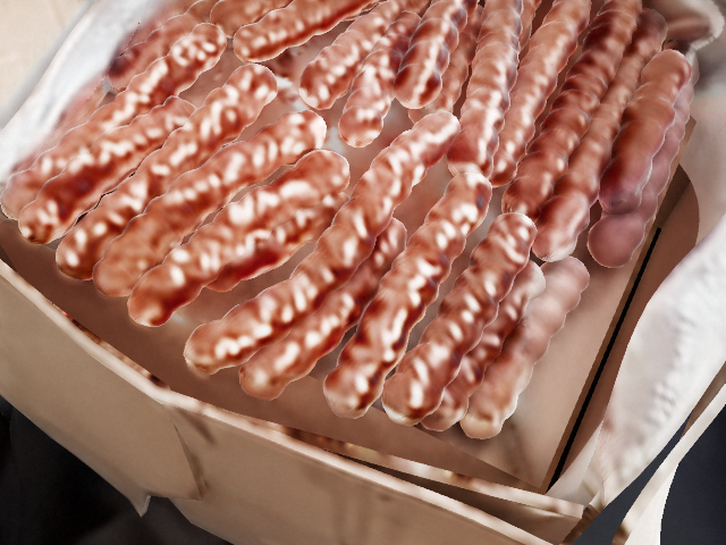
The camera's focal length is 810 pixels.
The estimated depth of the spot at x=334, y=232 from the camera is 27.3 cm.
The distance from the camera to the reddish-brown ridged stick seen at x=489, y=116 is 30.1 cm.
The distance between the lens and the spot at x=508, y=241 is 27.8 cm.
